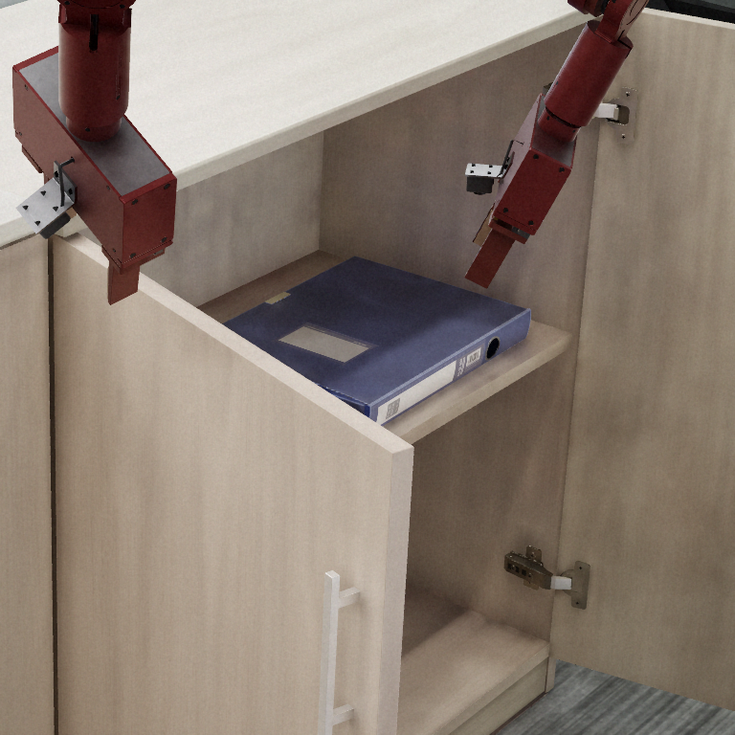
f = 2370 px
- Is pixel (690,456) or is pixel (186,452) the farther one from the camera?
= pixel (690,456)
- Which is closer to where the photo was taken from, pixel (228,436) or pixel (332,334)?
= pixel (228,436)
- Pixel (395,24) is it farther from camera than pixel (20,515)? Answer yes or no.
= Yes
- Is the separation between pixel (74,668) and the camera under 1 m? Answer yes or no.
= No
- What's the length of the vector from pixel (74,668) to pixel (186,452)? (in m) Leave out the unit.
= 0.33
